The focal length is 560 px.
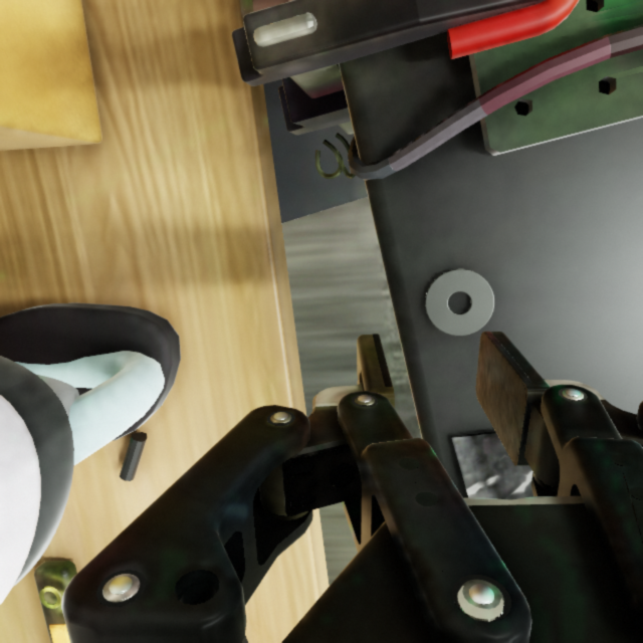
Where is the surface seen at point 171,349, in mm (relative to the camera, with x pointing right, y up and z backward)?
(-83, -15, -311)

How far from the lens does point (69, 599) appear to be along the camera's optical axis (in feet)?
0.246

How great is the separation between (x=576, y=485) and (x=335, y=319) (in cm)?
93.1

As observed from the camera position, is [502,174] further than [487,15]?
Yes

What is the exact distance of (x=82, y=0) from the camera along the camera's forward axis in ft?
0.963

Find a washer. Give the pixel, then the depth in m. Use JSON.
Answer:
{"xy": [438, 298], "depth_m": 0.209}

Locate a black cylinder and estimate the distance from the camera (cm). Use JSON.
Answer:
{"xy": [130, 475], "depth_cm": 33.5}

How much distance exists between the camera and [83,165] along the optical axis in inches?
12.27

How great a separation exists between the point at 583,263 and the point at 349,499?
13.1 cm

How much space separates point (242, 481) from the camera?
9.9 cm

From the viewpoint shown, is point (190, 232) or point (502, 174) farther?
point (190, 232)

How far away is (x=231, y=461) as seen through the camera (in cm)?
10.3

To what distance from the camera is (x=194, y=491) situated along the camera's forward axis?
95mm

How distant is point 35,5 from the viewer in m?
0.257

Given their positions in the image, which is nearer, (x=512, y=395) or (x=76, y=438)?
(x=512, y=395)

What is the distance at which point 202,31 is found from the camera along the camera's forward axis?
287 mm

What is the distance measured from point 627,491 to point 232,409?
0.262 m

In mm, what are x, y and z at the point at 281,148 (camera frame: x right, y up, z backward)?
(-69, 300, -977)

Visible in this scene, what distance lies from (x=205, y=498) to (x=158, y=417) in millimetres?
257
